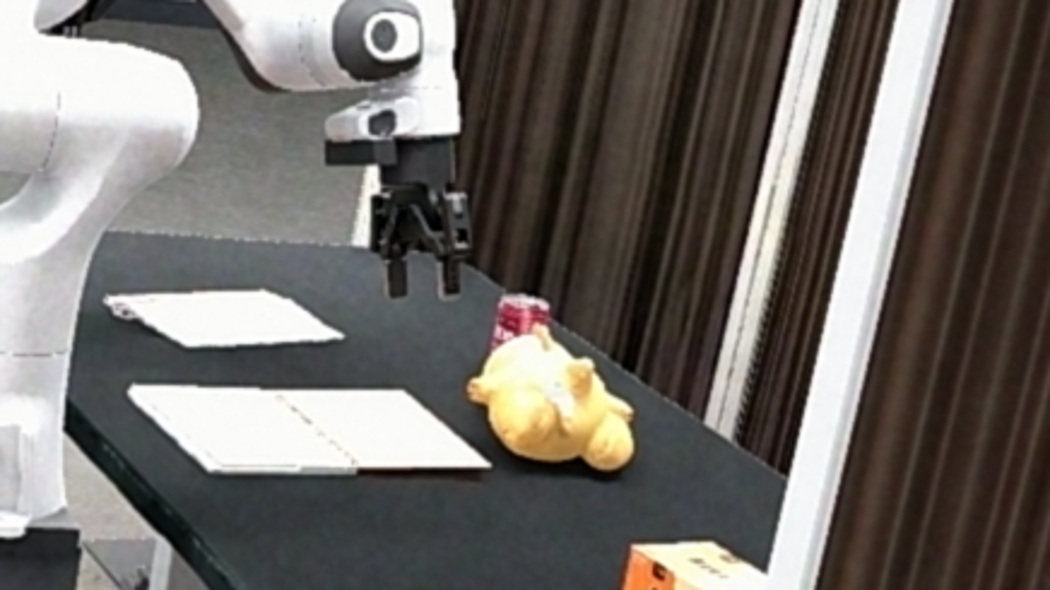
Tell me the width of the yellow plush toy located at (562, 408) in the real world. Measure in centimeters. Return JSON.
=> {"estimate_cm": 11}
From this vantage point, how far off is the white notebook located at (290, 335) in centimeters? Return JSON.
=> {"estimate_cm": 308}
